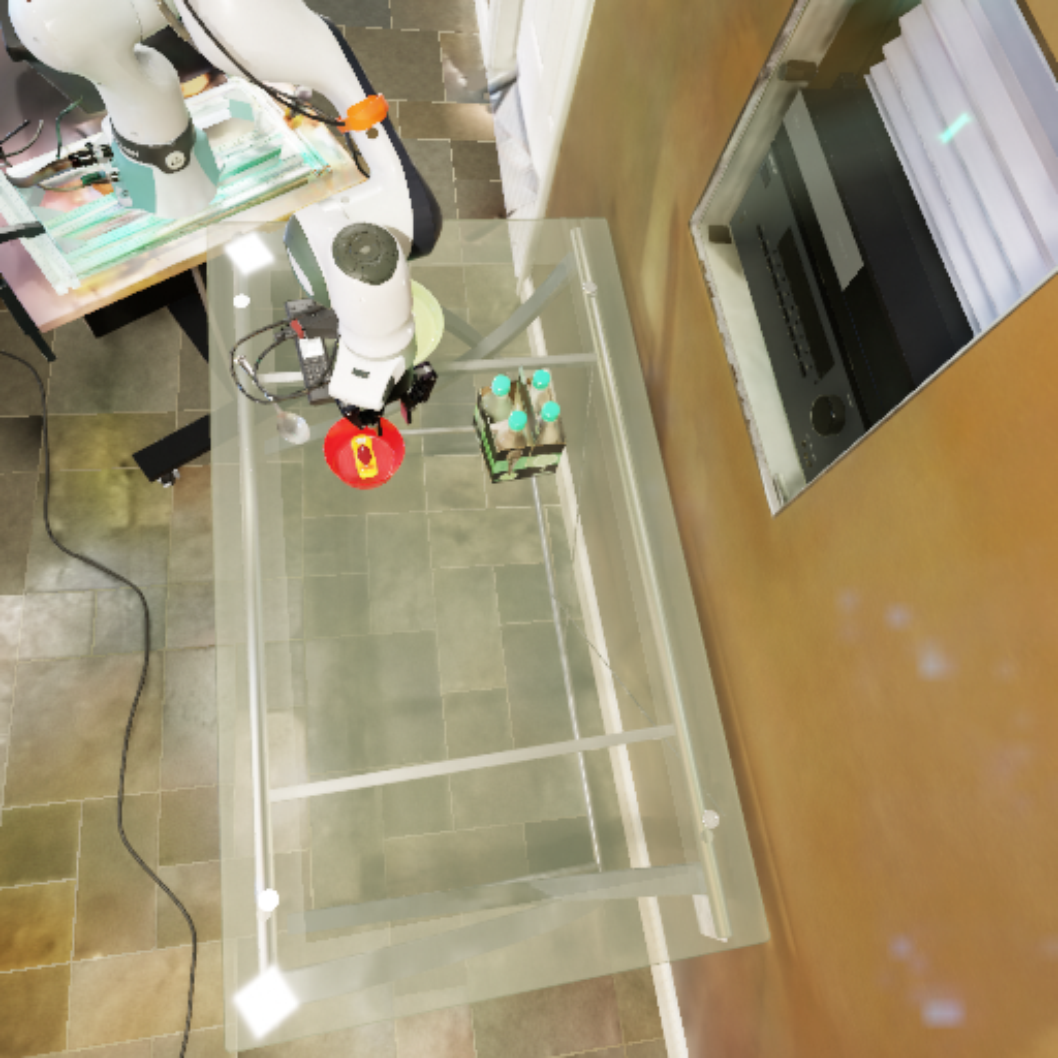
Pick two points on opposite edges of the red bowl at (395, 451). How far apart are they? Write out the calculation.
Actual size: about 11.9 cm
Edges: (324, 453), (404, 453)
Size in pixels = 404 - 324 = 80 px
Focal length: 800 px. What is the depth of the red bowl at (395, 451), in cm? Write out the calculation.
Distance from the camera = focal length * actual size / size in pixels = 800 * 11.9 / 80 = 119.0 cm
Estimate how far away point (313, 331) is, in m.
0.996
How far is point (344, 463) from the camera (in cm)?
124.3
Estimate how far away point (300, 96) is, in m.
1.380
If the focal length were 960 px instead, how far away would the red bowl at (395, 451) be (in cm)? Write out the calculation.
Distance from the camera = focal length * actual size / size in pixels = 960 * 11.9 / 80 = 142.8 cm
